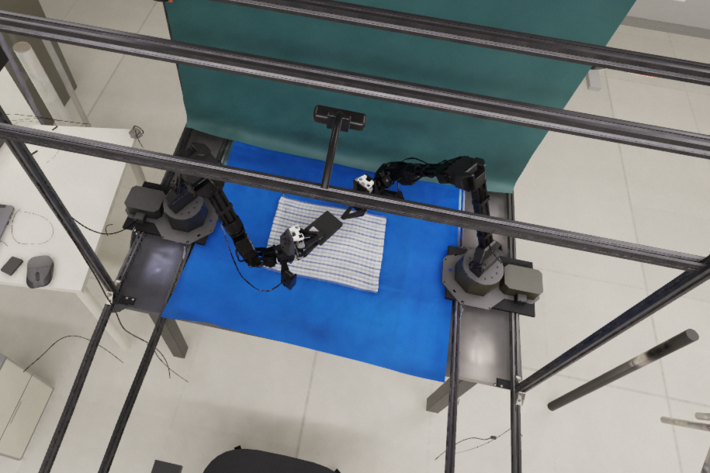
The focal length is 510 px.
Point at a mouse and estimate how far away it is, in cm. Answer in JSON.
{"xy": [43, 277], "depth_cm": 151.8}
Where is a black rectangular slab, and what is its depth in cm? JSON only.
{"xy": [326, 222], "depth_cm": 150.0}
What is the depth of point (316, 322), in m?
1.492
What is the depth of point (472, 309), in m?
1.544
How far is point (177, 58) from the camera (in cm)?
63.2
